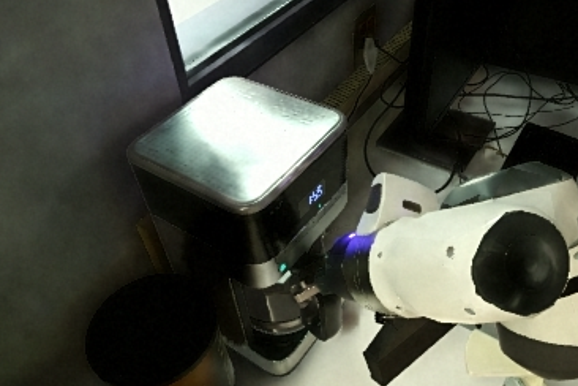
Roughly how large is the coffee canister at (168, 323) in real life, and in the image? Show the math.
Physical size ~ 16.3 cm
Endpoints: (90, 363), (212, 302)
Apparent size = sqrt((212 - 90)**2 + (363 - 302)**2) = 136 px
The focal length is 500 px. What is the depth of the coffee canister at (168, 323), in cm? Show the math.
Distance from the camera = focal length * physical size / apparent size = 500 * 16.3 / 136 = 59.9 cm
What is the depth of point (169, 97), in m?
0.68
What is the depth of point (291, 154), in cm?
54.7
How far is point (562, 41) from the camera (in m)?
1.41
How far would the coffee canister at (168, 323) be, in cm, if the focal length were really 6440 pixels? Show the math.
Distance from the camera = focal length * physical size / apparent size = 6440 * 16.3 / 136 = 771.9 cm
